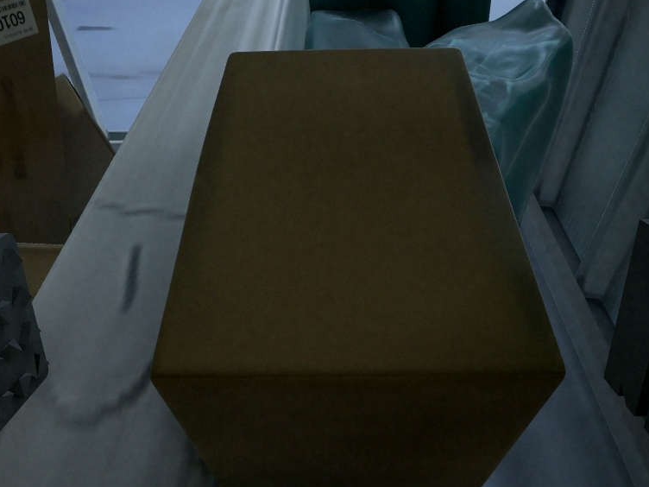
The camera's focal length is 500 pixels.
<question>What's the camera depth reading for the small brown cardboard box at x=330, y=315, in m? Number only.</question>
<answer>0.071</answer>
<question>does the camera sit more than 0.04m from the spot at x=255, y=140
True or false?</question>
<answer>True</answer>
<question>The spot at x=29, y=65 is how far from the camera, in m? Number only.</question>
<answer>0.567</answer>
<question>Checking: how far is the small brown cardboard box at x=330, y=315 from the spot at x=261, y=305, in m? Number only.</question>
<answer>0.010</answer>
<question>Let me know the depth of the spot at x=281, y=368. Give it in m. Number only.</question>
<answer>0.066</answer>
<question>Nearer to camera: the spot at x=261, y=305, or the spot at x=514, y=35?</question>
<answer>spot at x=261, y=305</answer>
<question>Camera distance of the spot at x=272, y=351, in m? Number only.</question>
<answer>0.067</answer>
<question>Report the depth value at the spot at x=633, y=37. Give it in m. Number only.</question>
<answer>0.553</answer>
